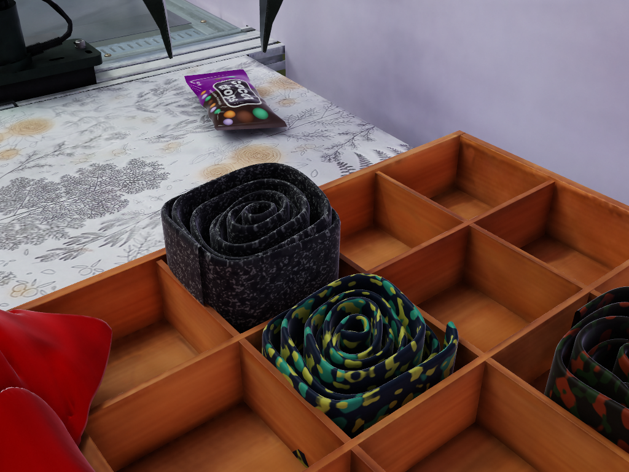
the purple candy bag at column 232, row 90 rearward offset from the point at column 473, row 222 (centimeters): 25
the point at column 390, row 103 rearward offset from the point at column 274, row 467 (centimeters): 38
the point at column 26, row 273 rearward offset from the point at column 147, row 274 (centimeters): 7
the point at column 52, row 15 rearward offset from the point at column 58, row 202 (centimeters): 39
